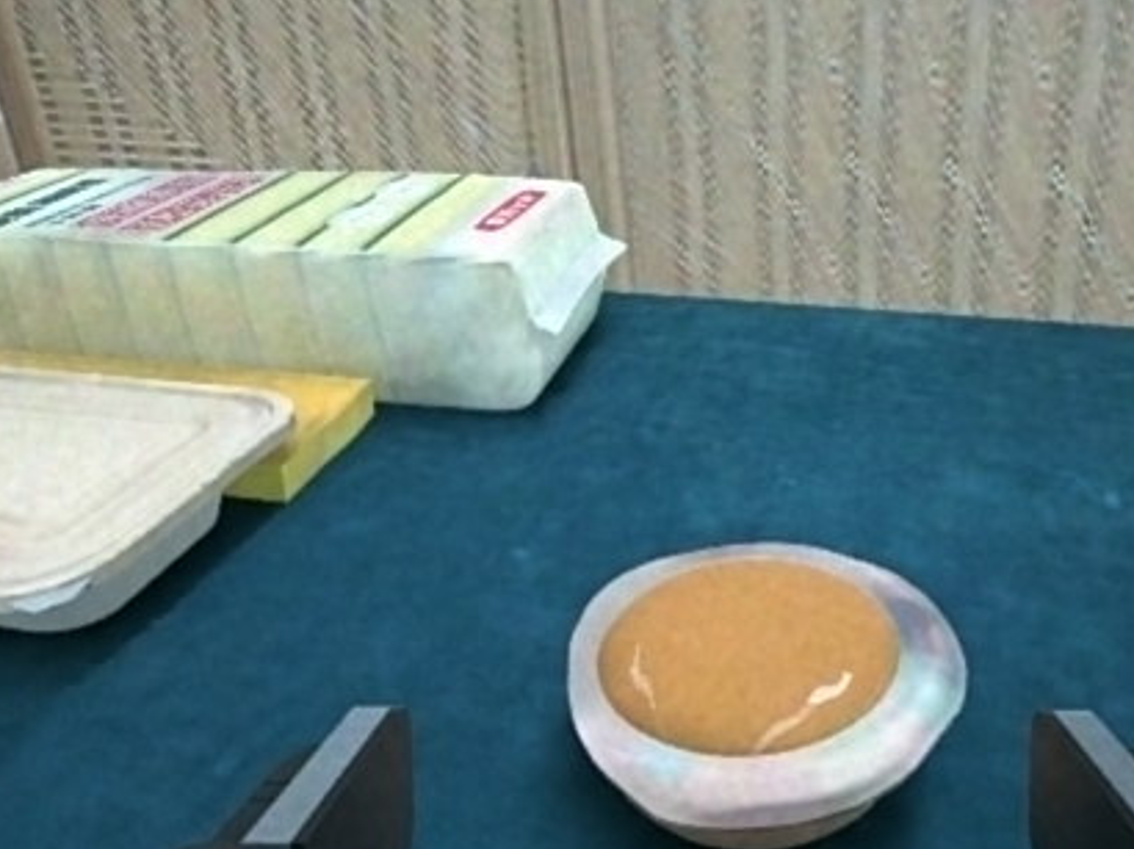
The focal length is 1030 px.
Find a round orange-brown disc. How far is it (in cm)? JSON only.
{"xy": [662, 673], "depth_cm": 21.7}
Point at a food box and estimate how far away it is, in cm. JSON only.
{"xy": [4, 532], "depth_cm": 30.0}
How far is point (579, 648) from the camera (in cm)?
23.9
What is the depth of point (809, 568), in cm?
24.8
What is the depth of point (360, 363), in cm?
42.3
